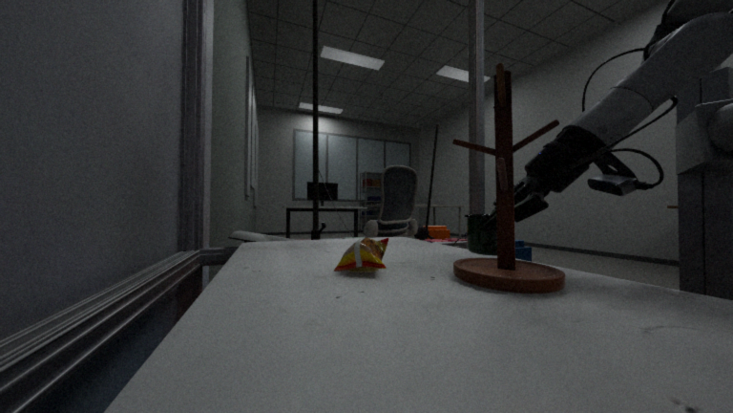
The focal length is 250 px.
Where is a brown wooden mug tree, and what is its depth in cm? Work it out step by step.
Location: (506, 266)
Endpoints: (508, 70), (509, 292)
Apparent size = sqrt((509 - 508)^2 + (292 - 70)^2) = 222 px
Real size: about 31.8 cm
Depth = focal length * real size / apparent size = 250 * 31.8 / 222 = 35.8 cm
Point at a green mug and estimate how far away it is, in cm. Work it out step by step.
Location: (475, 243)
Endpoints: (481, 214), (481, 254)
Apparent size = 254 - 214 = 40 px
Real size: about 7.9 cm
Depth = focal length * real size / apparent size = 250 * 7.9 / 40 = 49.4 cm
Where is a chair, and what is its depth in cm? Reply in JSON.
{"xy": [396, 186], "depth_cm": 207.3}
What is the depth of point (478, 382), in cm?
15.1
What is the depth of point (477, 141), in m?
1.407
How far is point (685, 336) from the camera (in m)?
0.209
